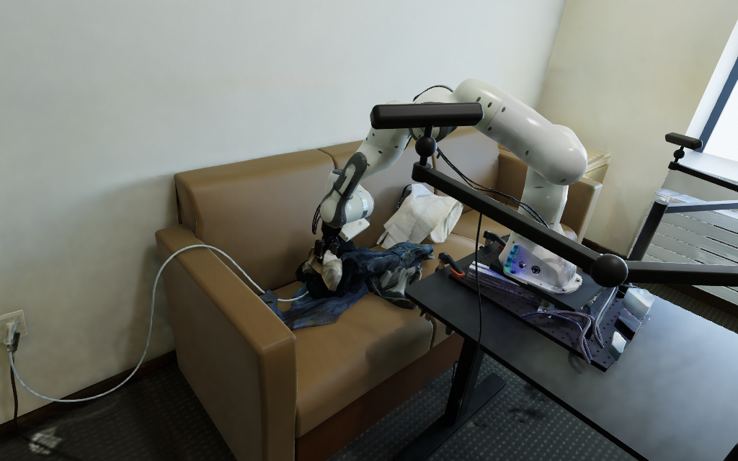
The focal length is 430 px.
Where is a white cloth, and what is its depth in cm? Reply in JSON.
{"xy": [425, 213], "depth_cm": 186.4}
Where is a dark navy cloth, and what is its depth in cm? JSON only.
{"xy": [347, 279], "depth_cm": 152.4}
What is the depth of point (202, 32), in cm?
134.8
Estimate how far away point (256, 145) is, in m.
1.64
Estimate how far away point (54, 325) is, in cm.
141.8
